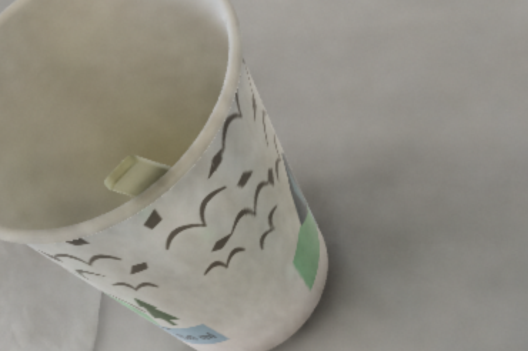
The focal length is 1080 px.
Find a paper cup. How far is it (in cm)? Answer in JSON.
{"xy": [143, 56], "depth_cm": 32.8}
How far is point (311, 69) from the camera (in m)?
0.407
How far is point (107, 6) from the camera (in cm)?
31.2
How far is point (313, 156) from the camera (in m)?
0.388
